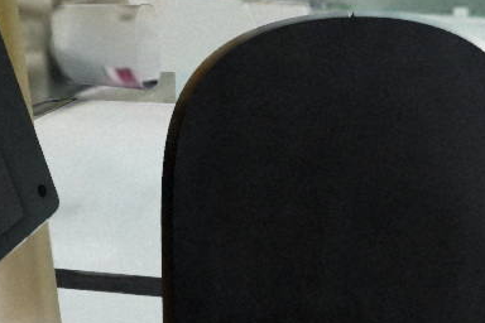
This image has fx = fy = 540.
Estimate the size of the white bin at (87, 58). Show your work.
Physical size ≈ 39.4 cm
Edges: (55, 48), (160, 47)
Apparent size = √((160 - 55)² + (48 - 47)²) = 105 px
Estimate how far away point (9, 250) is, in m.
0.190
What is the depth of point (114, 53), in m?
1.838
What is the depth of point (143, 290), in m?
1.419
